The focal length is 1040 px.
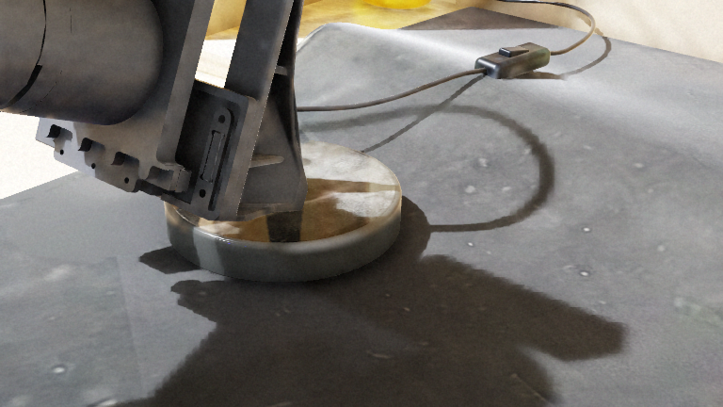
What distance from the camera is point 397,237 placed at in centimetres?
52.9

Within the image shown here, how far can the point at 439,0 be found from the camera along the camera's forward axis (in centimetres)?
88.6

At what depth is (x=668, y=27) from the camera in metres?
0.775

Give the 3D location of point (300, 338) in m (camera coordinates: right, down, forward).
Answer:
(-0.026, 0.058, 0.445)

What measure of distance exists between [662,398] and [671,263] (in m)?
0.110

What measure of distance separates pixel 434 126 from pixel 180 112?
0.810 feet

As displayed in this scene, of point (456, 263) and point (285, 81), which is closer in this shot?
point (285, 81)

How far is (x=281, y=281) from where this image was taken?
48.3 centimetres

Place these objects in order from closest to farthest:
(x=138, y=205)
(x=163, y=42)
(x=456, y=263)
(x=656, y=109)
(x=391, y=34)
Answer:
(x=163, y=42) → (x=456, y=263) → (x=138, y=205) → (x=656, y=109) → (x=391, y=34)

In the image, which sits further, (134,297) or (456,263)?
(456,263)

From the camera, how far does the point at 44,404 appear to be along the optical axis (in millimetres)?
398

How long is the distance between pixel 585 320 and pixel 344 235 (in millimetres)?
116

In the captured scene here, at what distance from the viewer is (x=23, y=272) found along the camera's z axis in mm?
484

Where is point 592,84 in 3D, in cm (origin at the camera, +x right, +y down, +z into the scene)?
(15.3, -7.9, 69.2)

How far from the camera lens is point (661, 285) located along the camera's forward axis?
1.622 feet

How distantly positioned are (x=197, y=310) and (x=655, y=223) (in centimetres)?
24.0

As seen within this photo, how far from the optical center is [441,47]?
71.8cm

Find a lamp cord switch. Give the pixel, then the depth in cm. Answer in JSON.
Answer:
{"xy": [503, 60], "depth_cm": 65.8}
